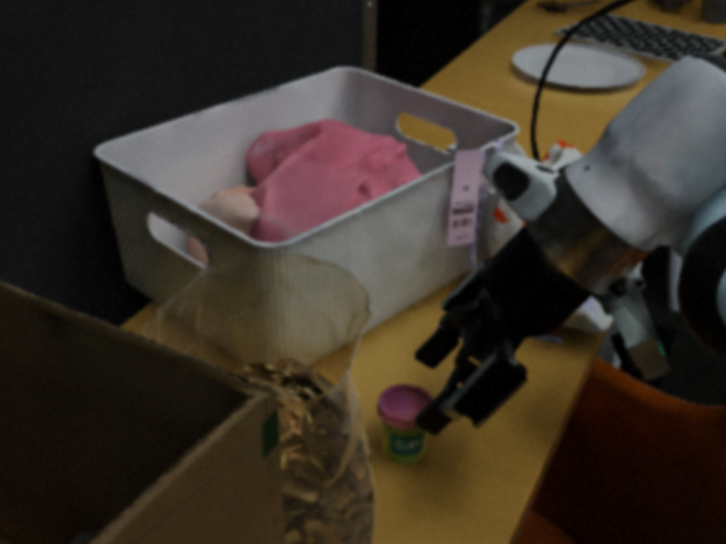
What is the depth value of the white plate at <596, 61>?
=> roughly 1678 mm
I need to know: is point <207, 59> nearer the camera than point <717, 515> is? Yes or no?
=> no
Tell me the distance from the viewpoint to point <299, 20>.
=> roughly 1207 mm
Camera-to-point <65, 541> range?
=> roughly 628 mm
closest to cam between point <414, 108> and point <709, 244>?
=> point <709, 244>
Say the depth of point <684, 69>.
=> roughly 575 mm
